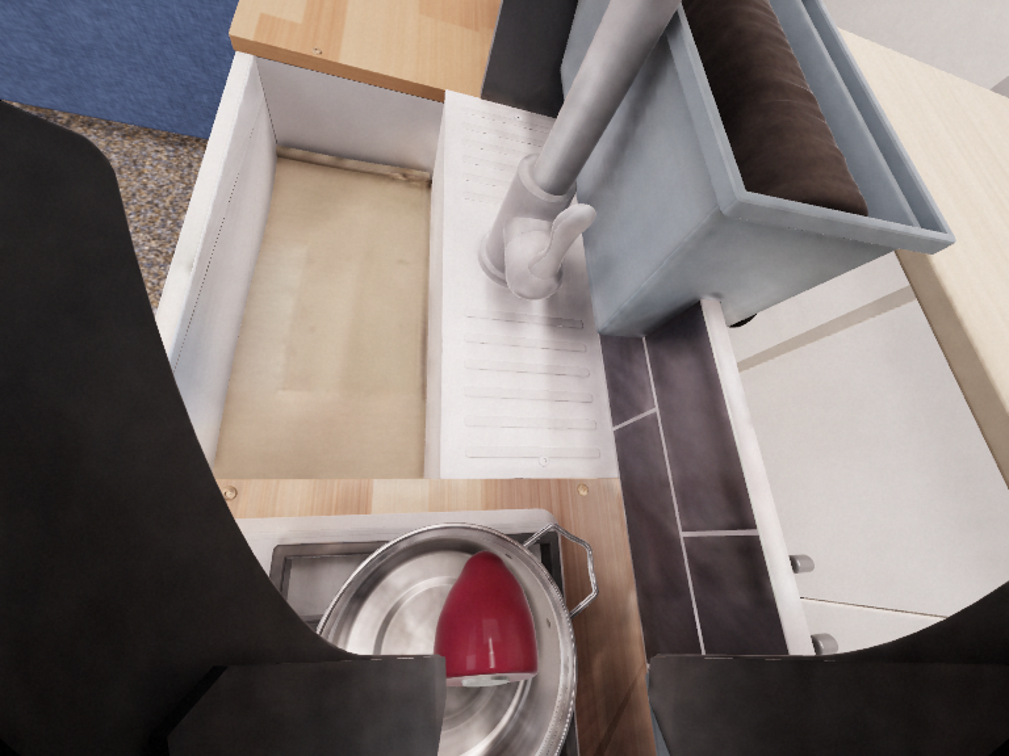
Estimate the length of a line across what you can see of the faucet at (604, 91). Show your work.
True size ~ 2.3 cm
Edges: (576, 74), (621, 101)
Apparent size = sqrt((621 - 576)**2 + (101 - 74)**2) = 52 px
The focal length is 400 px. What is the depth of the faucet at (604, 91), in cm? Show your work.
Depth = focal length * true size / apparent size = 400 * 2.3 / 52 = 17.7 cm
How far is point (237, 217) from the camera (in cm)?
30.0
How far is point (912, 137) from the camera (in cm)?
42.5
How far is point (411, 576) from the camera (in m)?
0.175
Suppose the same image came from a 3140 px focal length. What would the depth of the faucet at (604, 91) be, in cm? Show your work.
Depth = focal length * true size / apparent size = 3140 * 2.3 / 52 = 138.9 cm
